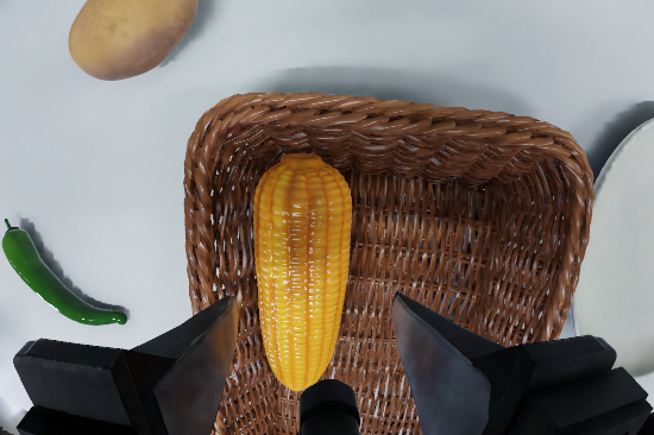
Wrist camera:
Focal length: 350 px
<question>Move the jaws to point at the orange yellow corn at (318, 202): how far each way? (Unit: cm)</question>
<answer>right 0.1 cm, then up 3.4 cm</answer>
<question>Give the along-axis distance from the fingertip plane to the green vegetable at (44, 284). (Unit: cm)</question>
<answer>~11.0 cm</answer>
<question>Straight-line distance, gripper fingertips to the brown potato at (131, 11)? (Unit: cm)</question>
<answer>~17.6 cm</answer>
